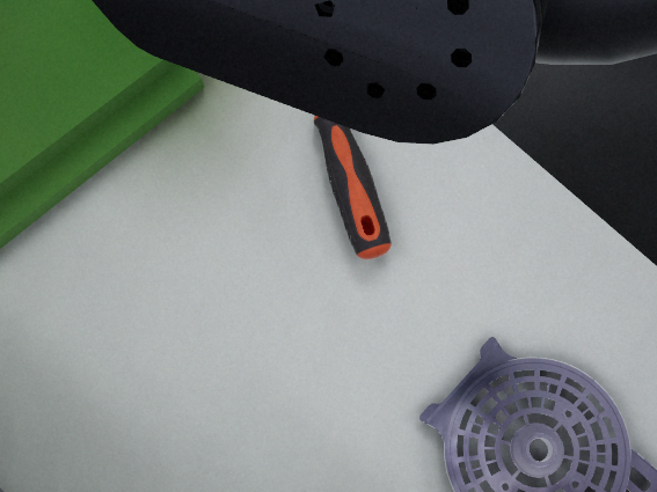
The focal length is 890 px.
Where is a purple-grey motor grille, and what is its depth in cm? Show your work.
Pixel: (453, 409)
Opposite edges: (421, 414), (620, 414)
Apparent size = 620 - 421 = 199 px
Actual size ~ 12.4 cm
Distance = focal length * actual size / apparent size = 890 * 12.4 / 199 = 55.5 cm
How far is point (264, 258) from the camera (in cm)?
58.7
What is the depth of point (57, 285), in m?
0.578
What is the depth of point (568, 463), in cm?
57.2
